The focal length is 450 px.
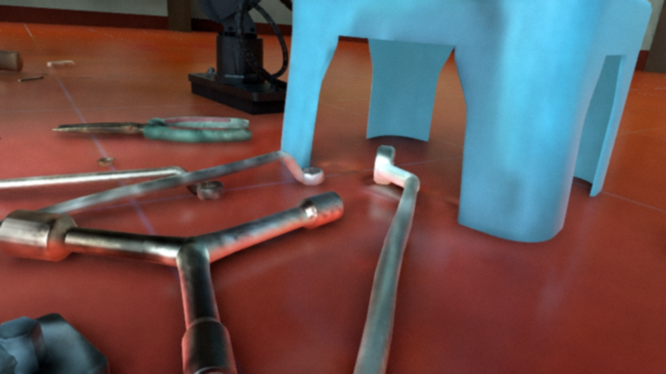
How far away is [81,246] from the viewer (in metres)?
0.19

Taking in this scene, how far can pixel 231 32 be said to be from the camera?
1.876 ft

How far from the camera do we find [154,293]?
7.12 inches

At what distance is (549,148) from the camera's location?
9.21 inches

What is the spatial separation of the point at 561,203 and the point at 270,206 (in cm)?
16.9

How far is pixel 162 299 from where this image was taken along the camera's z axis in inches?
6.98

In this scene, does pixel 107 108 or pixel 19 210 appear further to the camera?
pixel 107 108

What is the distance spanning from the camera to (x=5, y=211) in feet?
0.80

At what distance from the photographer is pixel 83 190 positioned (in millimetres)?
280

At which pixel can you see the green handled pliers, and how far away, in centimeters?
(160, 128), 39.9 centimeters

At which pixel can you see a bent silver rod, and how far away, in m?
[384, 272], 0.169 m

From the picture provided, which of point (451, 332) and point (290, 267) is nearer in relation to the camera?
point (451, 332)

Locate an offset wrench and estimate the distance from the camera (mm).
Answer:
[193, 177], 263 mm

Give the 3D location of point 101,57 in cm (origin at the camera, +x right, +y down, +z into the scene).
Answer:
(-55.8, -31.3, 108.5)

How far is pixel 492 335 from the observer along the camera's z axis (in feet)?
0.56

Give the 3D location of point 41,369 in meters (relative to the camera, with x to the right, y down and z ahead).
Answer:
(-0.082, 0.051, 0.127)

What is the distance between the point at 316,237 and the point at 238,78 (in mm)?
395

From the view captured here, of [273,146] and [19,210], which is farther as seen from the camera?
[273,146]

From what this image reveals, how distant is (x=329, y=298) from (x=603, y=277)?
137 millimetres

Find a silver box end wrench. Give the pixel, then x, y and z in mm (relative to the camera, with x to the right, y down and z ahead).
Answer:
(121, 174), at (-124, -7, 265)

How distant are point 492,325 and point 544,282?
0.167 feet
